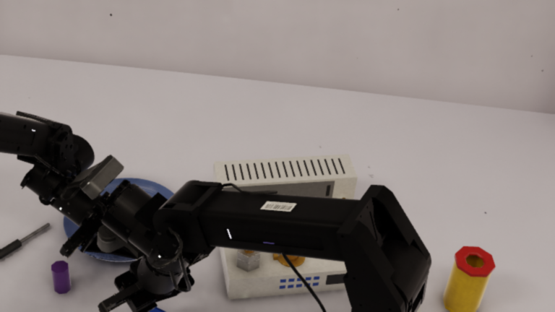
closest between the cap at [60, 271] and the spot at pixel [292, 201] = the spot at pixel [292, 201]
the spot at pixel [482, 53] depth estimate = 1.57 m
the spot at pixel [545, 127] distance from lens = 1.60 m
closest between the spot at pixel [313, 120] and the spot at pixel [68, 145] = the spot at pixel [68, 145]
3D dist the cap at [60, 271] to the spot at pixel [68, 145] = 0.18 m
